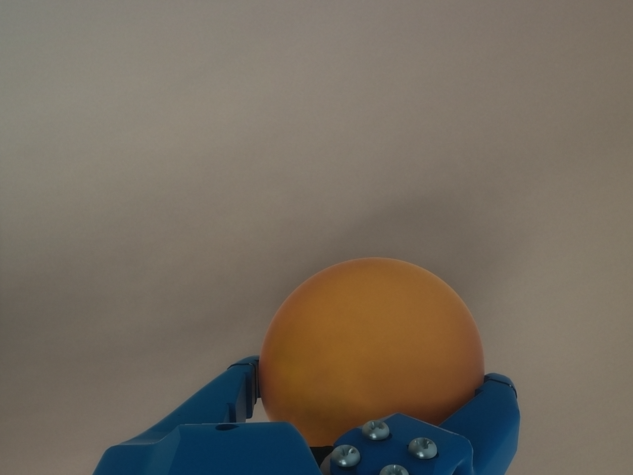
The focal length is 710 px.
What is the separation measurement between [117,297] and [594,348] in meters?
0.214

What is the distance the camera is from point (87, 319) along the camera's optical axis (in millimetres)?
230

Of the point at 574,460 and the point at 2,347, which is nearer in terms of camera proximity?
the point at 2,347

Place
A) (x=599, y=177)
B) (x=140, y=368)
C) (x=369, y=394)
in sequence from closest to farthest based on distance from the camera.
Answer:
(x=369, y=394)
(x=140, y=368)
(x=599, y=177)

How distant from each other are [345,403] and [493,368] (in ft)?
0.488

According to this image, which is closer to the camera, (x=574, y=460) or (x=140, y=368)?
(x=140, y=368)

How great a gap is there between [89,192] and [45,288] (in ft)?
0.109

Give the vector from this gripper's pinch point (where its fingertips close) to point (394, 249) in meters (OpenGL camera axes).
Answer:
(0.028, 0.031, -0.053)

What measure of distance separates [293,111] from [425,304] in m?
0.085

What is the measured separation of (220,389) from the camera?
0.598 ft

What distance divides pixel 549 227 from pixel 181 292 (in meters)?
0.151

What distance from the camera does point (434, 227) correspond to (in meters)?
0.270

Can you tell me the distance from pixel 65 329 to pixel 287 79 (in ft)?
0.351

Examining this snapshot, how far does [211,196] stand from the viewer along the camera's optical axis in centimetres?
23.2

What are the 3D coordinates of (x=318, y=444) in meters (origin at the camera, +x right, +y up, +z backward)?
(0.000, -0.052, -0.180)

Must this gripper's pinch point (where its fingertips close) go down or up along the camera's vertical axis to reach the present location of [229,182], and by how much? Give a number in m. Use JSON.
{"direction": "up", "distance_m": 0.053}

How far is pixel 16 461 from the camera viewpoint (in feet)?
0.774

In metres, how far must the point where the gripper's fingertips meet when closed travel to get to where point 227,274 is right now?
0.050

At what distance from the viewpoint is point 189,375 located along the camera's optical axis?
25.0 cm

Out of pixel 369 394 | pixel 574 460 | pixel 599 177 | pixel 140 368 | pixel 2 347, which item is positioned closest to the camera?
pixel 369 394

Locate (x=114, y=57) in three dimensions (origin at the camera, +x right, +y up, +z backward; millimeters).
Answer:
(-59, 52, -208)

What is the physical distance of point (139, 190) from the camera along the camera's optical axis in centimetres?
22.3

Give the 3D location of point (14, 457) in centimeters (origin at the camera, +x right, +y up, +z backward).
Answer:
(-10.0, -7.2, -23.5)

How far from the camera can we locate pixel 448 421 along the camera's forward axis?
168 millimetres

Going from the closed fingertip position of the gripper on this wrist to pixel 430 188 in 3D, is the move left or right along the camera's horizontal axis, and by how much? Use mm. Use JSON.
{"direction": "right", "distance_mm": 41}

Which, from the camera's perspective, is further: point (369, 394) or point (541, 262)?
point (541, 262)

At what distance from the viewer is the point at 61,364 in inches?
9.10
